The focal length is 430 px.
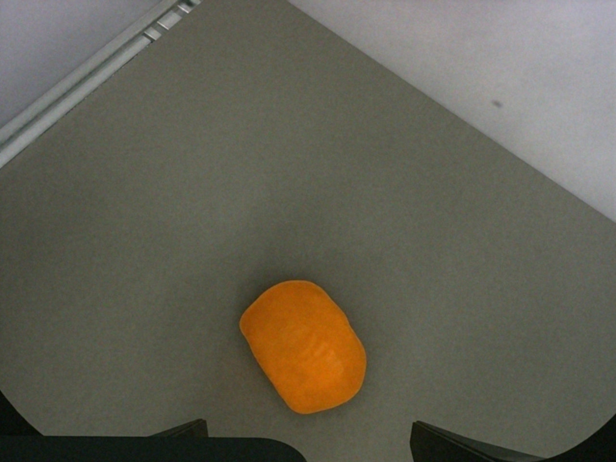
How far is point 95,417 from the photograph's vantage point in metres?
0.28

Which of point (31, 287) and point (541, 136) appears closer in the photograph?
point (31, 287)

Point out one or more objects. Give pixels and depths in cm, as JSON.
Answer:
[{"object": "orange fake food", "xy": [300, 363], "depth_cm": 25.2}]

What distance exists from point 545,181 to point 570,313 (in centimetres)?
13.1

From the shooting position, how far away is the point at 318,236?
0.36 metres

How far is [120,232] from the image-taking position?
327 millimetres

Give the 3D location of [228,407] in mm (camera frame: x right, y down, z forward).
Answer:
(-55, 123, 299)

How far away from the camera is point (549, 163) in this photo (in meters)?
0.42

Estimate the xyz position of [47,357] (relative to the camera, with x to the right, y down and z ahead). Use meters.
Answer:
(-0.176, 0.085, 0.288)

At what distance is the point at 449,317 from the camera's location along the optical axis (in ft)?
1.17

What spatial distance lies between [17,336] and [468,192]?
15.03 inches

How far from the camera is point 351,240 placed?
1.189ft

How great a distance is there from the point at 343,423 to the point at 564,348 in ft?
0.68

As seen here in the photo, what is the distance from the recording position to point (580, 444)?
6.5 centimetres

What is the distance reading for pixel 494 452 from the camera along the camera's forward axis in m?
0.10

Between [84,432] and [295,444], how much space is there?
0.14 metres

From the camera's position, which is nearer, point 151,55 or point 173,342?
point 173,342

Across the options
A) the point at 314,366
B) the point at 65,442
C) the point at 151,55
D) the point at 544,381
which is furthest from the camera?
the point at 151,55
